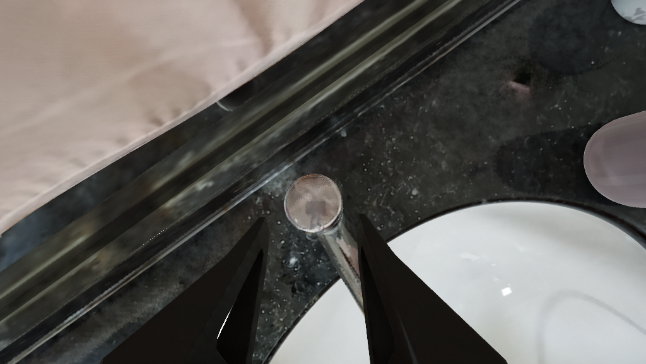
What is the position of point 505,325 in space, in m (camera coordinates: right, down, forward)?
(0.234, 0.184, 0.330)

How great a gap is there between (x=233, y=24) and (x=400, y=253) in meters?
0.333

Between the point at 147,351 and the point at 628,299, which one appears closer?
the point at 147,351

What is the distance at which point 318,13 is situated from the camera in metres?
0.079

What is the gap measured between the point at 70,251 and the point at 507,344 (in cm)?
44.6

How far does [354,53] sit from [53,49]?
139mm

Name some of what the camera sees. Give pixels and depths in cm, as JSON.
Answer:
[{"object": "chrome tap", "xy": [313, 205], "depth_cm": 13.3}]

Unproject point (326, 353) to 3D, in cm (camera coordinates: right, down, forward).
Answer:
(0.5, 22.4, 33.7)

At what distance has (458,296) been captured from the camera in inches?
13.89

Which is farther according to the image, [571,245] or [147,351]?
[571,245]

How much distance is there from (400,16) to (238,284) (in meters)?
0.163

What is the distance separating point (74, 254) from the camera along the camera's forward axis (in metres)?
0.153

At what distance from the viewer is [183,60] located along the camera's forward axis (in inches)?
2.58

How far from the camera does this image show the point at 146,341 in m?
0.061

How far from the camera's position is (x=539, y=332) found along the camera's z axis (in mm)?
308

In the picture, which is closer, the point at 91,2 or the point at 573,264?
the point at 91,2

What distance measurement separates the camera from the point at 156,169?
5.01 inches

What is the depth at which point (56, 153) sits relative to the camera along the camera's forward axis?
0.068 metres
